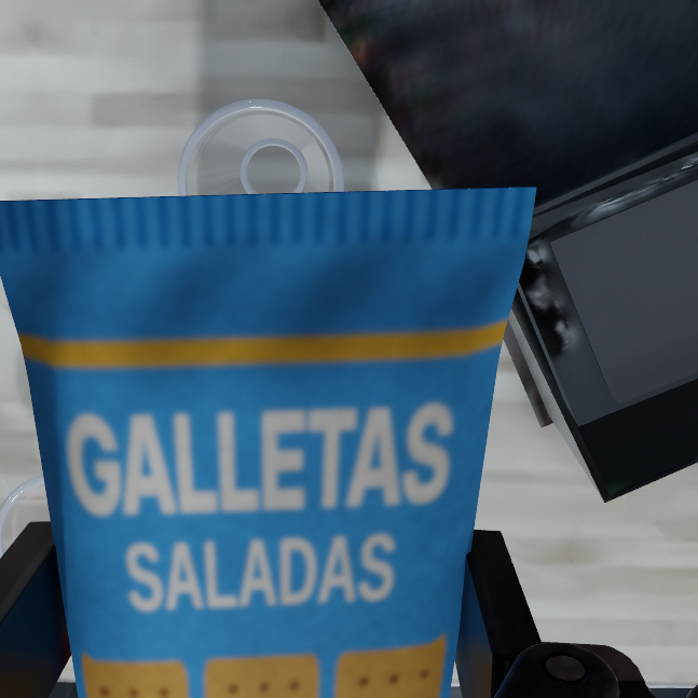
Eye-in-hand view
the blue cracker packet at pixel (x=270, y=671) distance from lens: 0.145 m
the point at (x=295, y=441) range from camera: 0.130 m
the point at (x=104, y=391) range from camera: 0.128 m
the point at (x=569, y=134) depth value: 0.265 m
